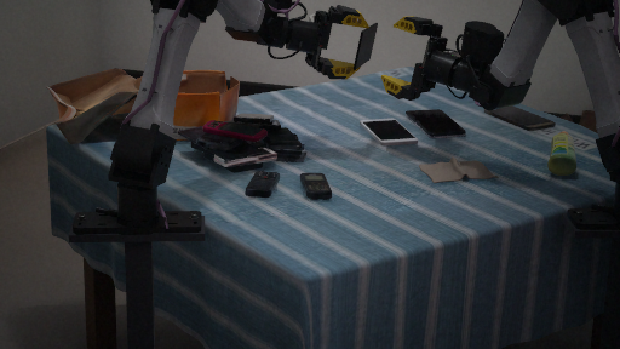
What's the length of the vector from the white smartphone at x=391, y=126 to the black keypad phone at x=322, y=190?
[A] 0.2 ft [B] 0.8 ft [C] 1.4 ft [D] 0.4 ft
C
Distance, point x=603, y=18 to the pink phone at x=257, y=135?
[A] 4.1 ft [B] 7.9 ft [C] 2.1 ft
C
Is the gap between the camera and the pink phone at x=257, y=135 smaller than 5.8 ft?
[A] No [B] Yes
A
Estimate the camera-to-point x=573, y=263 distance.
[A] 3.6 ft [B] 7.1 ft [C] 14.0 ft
B
